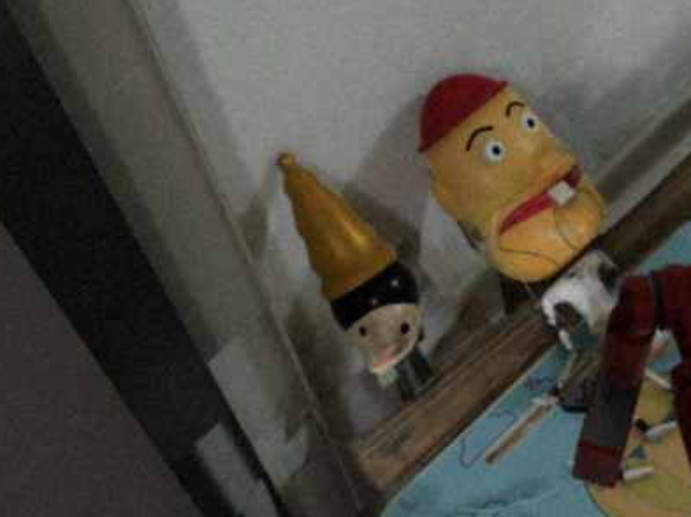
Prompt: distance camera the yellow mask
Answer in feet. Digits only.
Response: 4.6

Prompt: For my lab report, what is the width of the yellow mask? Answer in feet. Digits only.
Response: 0.5

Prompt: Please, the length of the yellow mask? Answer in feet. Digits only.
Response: 0.8

